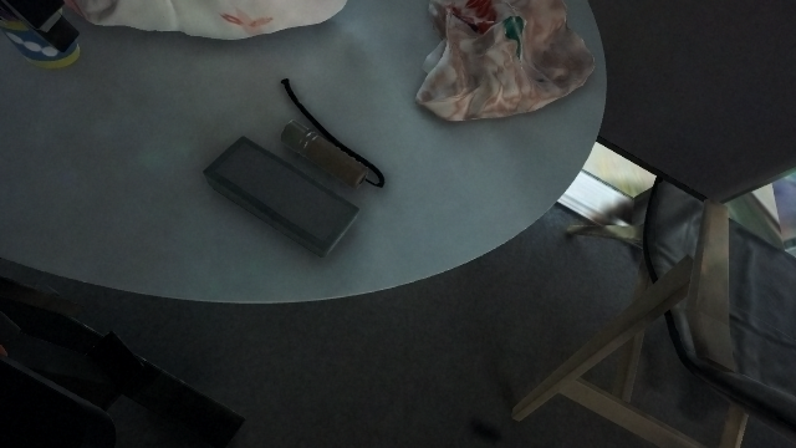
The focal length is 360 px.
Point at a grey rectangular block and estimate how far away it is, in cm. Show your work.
Position in the image: (246, 168)
Opposite edges: (219, 155), (343, 235)
Apparent size = √((343 − 219)² + (235 − 155)²) = 148 px
True size ≈ 12.6 cm
Depth = focal length × true size / apparent size = 360 × 12.6 / 148 = 30.6 cm
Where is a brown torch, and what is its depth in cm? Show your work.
Position in the image: (330, 157)
Opposite edges: (284, 128), (364, 181)
Apparent size = √((364 − 284)² + (181 − 128)²) = 96 px
True size ≈ 9.0 cm
Depth = focal length × true size / apparent size = 360 × 9.0 / 96 = 33.8 cm
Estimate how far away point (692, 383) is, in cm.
125.2
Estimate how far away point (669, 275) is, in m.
0.786
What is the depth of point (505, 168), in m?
0.434
